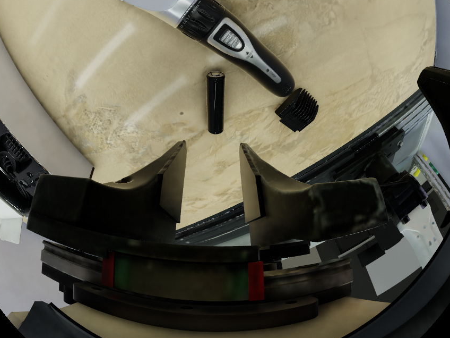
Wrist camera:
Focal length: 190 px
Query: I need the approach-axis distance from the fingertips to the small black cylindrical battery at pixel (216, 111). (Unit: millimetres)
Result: 49 mm.
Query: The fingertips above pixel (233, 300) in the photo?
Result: Yes.
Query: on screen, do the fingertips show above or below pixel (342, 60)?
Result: Below.
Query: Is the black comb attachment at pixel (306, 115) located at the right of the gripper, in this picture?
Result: Yes.
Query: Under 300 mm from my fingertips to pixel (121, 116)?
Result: Yes.
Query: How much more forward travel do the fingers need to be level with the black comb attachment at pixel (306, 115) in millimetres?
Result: 65 mm.
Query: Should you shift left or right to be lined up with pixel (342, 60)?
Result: Right.
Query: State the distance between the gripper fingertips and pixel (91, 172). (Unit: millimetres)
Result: 190 mm.
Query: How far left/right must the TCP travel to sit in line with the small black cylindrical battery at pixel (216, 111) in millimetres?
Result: 3 mm right.
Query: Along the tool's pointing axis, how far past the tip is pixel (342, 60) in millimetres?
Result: 104 mm.
